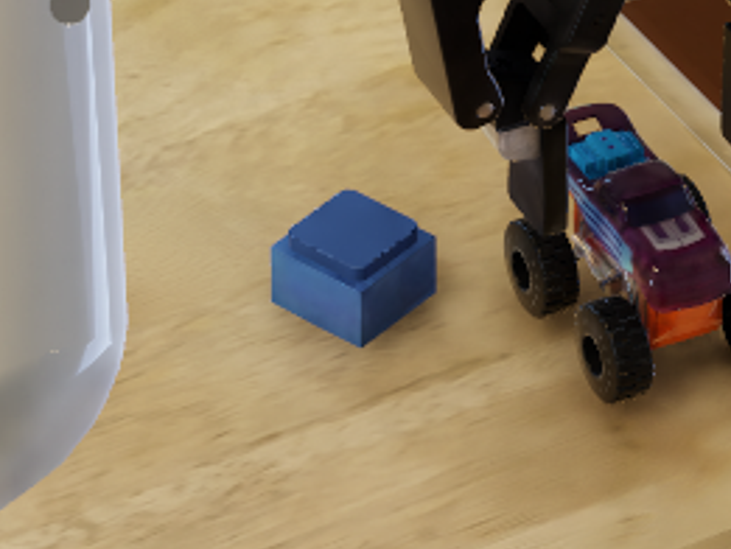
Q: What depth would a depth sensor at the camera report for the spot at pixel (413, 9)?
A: The spot at pixel (413, 9) sits about 6.0 ft away.
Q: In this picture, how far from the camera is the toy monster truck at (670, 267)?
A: Roughly 6.1 ft from the viewpoint.
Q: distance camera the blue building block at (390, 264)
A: Estimated at 6.3 ft.
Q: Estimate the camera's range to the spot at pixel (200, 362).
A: Somewhere near 6.3 ft.
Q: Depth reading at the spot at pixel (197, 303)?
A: Roughly 6.3 ft from the viewpoint.
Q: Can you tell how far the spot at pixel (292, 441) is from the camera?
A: It's roughly 6.2 ft from the lens.
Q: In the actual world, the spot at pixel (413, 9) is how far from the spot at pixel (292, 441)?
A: Roughly 0.4 ft.
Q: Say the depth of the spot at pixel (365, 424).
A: 6.2 ft or so.
